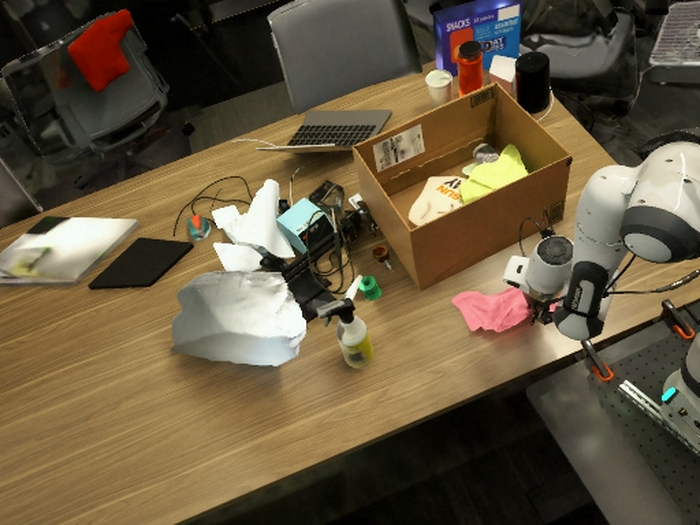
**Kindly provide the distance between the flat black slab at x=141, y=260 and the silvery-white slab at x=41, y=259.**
1.1 ft.

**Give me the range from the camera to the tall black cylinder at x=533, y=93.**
6.9 ft.

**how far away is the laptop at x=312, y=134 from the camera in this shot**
7.4 ft.

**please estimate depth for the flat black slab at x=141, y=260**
6.8 ft.

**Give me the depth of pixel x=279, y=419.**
5.5 ft.

